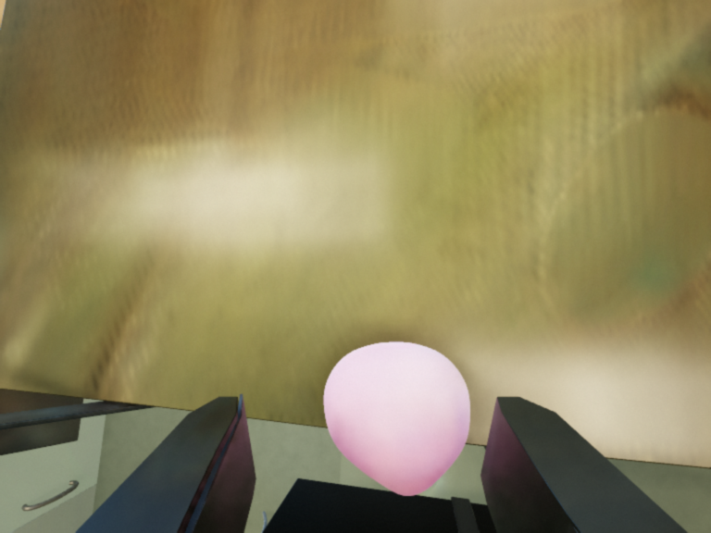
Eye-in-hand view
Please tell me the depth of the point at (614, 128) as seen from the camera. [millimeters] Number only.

119

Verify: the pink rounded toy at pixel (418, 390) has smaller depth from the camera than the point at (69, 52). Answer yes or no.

Yes

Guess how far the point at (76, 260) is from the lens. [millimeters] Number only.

148

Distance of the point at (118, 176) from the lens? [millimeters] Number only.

150

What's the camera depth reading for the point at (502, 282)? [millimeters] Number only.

119

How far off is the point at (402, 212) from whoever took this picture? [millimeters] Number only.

128

